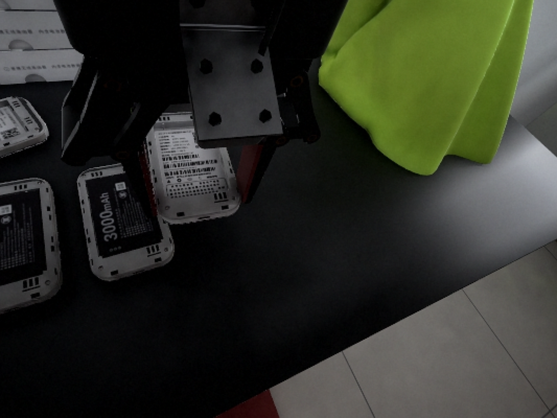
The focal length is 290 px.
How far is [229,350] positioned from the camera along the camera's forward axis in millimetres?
222

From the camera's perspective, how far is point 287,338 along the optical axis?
0.238 meters

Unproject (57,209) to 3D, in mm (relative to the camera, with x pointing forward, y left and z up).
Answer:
(243, 191, -1)

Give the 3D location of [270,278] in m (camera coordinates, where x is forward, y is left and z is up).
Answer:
(0.260, 0.008, -0.062)

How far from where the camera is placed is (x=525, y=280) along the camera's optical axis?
4.372 feet

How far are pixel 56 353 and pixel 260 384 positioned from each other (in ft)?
0.470

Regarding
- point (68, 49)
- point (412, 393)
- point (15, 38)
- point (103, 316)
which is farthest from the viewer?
point (412, 393)

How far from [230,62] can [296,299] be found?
209mm

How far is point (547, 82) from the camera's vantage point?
1.147 metres

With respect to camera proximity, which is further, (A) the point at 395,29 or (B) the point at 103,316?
(A) the point at 395,29

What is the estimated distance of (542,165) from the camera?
1.515 feet

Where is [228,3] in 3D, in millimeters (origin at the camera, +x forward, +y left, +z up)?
(85, 15, 60)

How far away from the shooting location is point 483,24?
335 millimetres

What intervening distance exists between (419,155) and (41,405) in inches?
16.56

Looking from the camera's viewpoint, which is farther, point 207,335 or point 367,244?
point 367,244

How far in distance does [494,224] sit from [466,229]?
0.150 ft

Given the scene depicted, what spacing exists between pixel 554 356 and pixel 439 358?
496 millimetres

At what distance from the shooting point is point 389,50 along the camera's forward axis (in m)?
0.365

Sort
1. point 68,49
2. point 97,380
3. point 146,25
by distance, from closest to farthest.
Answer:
point 146,25
point 97,380
point 68,49

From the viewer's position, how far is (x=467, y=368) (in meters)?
1.055

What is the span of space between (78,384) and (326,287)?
0.199 m

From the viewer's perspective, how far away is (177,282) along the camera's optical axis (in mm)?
238
